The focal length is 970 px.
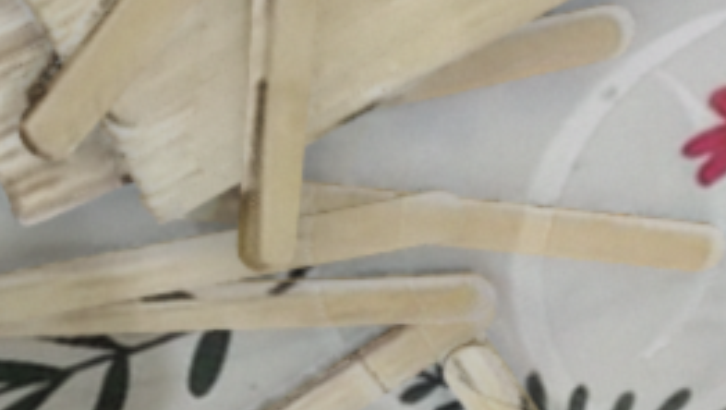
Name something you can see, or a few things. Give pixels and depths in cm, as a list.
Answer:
- wooden stick (267, 217): 17.2 cm

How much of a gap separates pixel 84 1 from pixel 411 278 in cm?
8.6

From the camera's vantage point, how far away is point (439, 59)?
0.168 meters

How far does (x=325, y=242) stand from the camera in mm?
198

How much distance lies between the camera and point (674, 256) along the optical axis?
20.9cm

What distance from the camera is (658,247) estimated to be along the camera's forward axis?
0.209m

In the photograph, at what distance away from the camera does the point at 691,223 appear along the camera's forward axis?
8.18 inches

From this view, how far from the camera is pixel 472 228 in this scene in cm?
20.3

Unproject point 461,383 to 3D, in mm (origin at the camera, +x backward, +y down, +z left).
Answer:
(-210, 39, -21)

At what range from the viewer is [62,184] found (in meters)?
0.180

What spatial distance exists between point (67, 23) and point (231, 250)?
59mm

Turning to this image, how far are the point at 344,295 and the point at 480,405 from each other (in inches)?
1.57

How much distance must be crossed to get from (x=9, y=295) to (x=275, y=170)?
0.228 feet

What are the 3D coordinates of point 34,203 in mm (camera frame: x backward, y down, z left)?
(-180, 0, 63)

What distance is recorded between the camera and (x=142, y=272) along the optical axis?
7.75 inches
